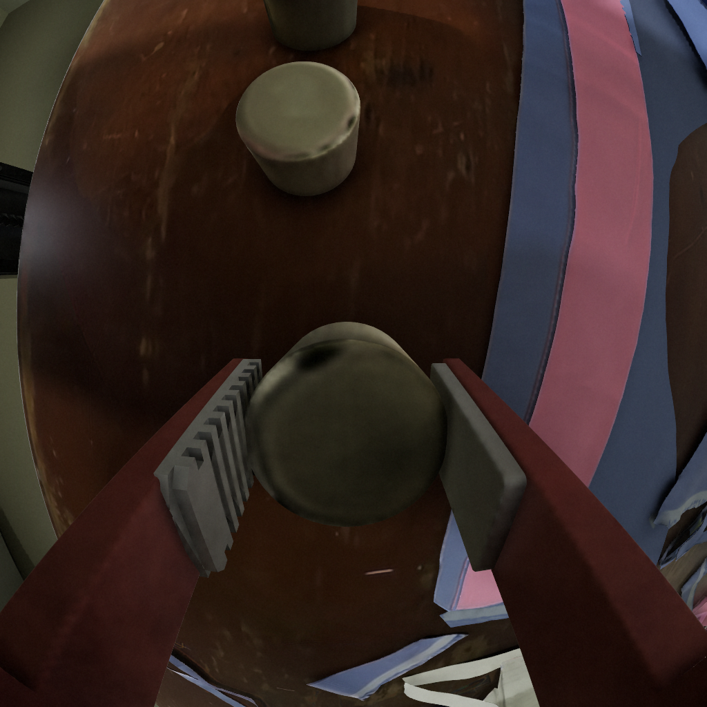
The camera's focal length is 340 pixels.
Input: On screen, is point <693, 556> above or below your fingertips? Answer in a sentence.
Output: Point <693, 556> appears below the fingertips in the camera image.
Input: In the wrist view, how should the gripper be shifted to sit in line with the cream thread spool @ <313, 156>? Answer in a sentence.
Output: The move is 0.9 centimeters to the left and 5.9 centimeters up.
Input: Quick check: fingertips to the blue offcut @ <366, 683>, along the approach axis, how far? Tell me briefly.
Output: Around 1.7 centimeters to go.
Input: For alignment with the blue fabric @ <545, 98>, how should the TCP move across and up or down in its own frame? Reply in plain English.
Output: 9.2 centimeters to the right and 11.1 centimeters up to line up with the blue fabric @ <545, 98>.
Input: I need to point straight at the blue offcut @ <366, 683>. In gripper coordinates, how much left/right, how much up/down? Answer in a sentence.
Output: To center the blue offcut @ <366, 683> on the tool axis, the gripper moves 1.1 centimeters to the right and 25.3 centimeters down.
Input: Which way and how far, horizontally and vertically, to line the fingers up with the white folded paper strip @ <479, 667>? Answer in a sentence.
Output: Shift 10.0 centimeters to the right and 25.4 centimeters down.
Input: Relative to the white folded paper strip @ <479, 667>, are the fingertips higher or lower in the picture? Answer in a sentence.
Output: The fingertips are higher in the picture.
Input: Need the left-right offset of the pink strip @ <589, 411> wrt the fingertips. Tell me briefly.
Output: For the pink strip @ <589, 411>: 11.7 centimeters to the right.
